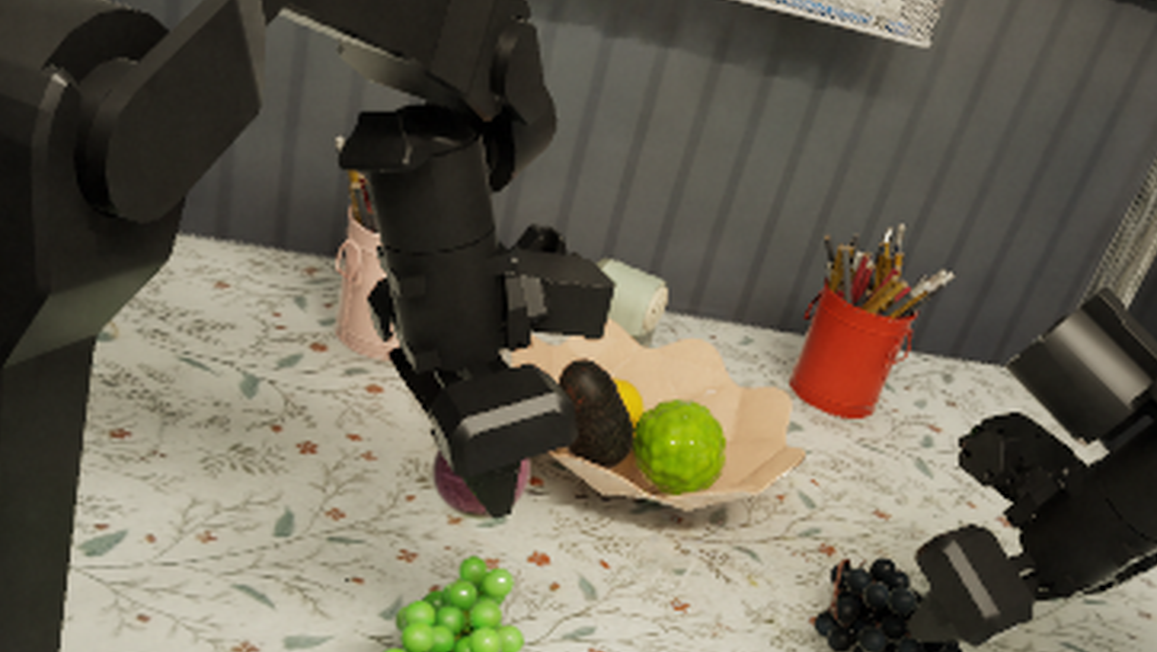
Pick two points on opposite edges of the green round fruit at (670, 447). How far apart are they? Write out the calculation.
True size ≈ 7.2 cm
Edge pixels: (632, 447), (725, 447)
Size in the image = 725 - 632 = 93 px
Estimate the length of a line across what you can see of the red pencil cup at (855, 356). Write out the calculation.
True size ≈ 8.9 cm
Edge pixels: (805, 338), (891, 369)
Size in the image = √((891 - 805)² + (369 - 338)²) = 91 px
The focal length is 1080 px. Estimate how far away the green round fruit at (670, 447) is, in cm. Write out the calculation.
Depth = focal length · true size / size in the image = 1080 · 7.2 / 93 = 83.6 cm
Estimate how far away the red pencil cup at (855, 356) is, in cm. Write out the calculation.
Depth = focal length · true size / size in the image = 1080 · 8.9 / 91 = 105.6 cm
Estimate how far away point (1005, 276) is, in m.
1.272
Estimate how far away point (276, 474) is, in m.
0.773
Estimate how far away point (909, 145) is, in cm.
116.3
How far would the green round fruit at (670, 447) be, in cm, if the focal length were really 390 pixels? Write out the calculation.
Depth = focal length · true size / size in the image = 390 · 7.2 / 93 = 30.2 cm
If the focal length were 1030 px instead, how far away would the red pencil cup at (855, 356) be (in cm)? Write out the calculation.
Depth = focal length · true size / size in the image = 1030 · 8.9 / 91 = 100.7 cm
